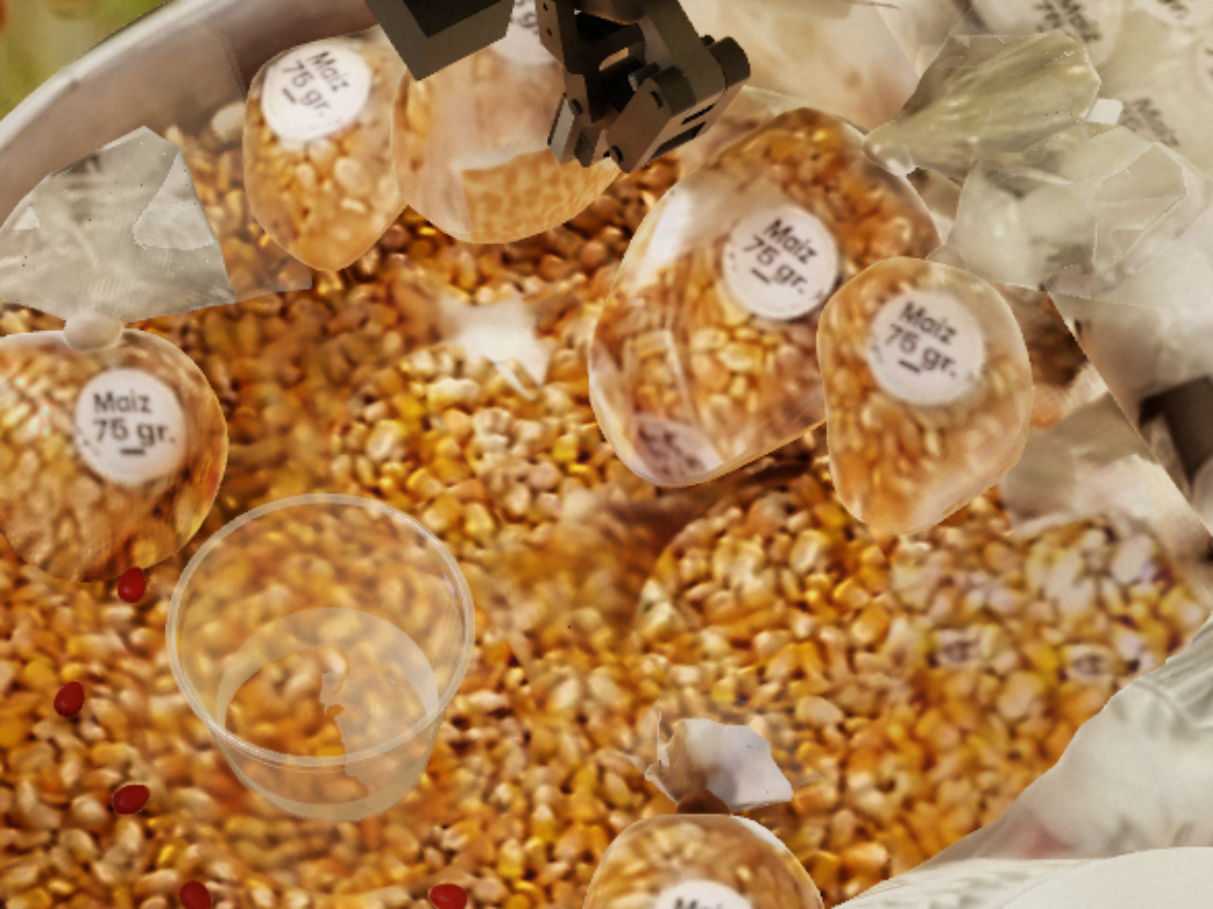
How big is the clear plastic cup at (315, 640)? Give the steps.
Physical span ≈ 7.9 cm
Opposite edges: (252, 793), (373, 502)
Apparent span = √((373 − 252)² + (793 − 502)²) = 315 px
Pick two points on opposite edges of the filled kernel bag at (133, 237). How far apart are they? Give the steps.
Physical span ≈ 14.1 cm
Opposite edges: (133, 28), (133, 565)
Apparent span = 565 − 28 = 537 px
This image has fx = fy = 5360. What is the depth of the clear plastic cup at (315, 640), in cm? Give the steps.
Distance from the camera = focal length × physical span / apparent span = 5360 × 7.9 / 315 = 134.4 cm
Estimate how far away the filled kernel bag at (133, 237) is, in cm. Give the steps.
Distance from the camera = focal length × physical span / apparent span = 5360 × 14.1 / 537 = 140.7 cm
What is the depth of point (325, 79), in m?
1.46
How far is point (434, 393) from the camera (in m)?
1.46
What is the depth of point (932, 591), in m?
1.44
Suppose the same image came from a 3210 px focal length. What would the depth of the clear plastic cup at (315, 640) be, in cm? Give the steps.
Distance from the camera = focal length × physical span / apparent span = 3210 × 7.9 / 315 = 80.5 cm
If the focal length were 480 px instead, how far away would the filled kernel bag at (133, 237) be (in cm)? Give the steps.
Distance from the camera = focal length × physical span / apparent span = 480 × 14.1 / 537 = 12.6 cm
